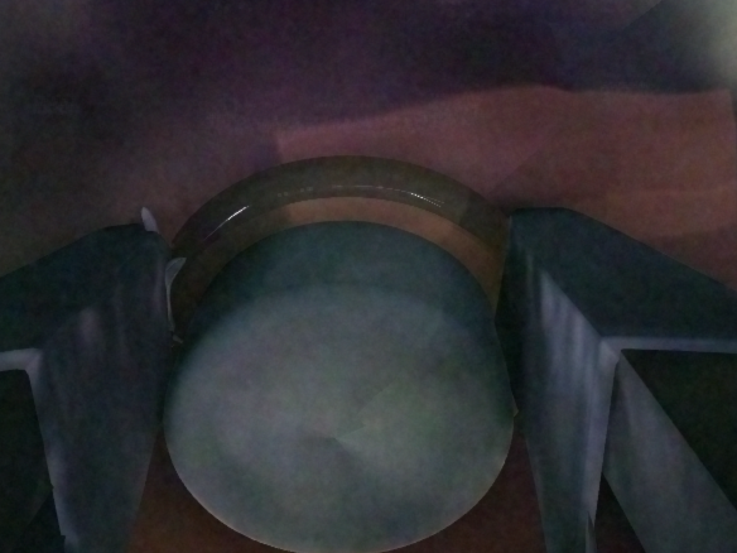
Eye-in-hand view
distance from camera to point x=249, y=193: 8.9 cm.
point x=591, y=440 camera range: 6.7 cm.
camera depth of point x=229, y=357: 8.2 cm.
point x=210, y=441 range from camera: 8.6 cm.
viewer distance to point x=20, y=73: 8.6 cm.
